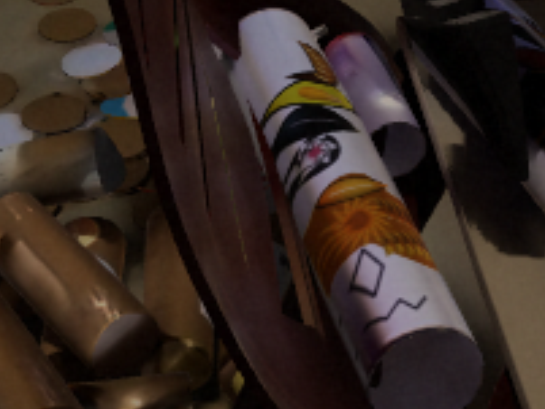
Q1. Say the depth of pixel (36,171). Round it. Answer in a sentence.
A1. From the viewpoint of this photo, pixel (36,171) is 1.5 m away.

Q2. Is the brown disc @ (31,117) less than 0.8 m from the camera?
A2. no

Q3. What is the true 3D distance from the brown disc @ (31,117) to pixel (42,255)? Round it. Answer in a sentence.
A3. The brown disc @ (31,117) and pixel (42,255) sit about 0.3 m from each other.

